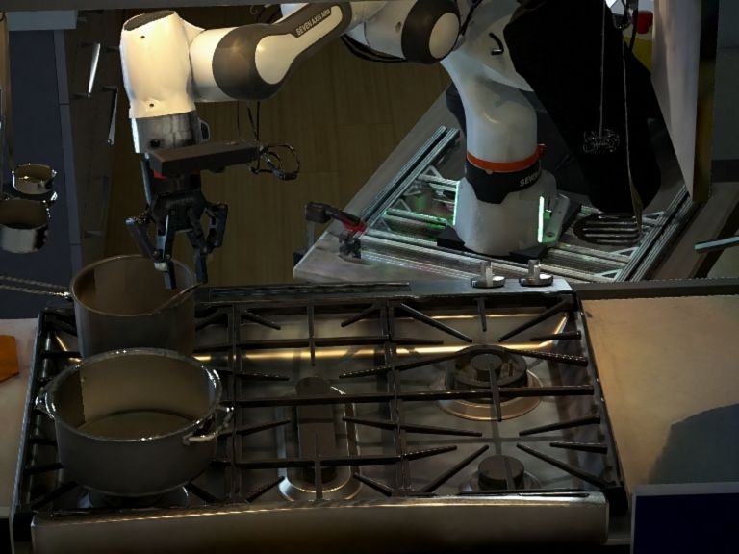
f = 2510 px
z offset the point at <533, 398> from the hanging utensil seen at <580, 222> ... 0.46 m
depth reading for the burner inner cap seen at <482, 362> ... 3.48 m
distance from camera to the steel pot seen at <124, 393> ... 3.31 m
viewer distance to the point at <551, 190> ... 4.08 m
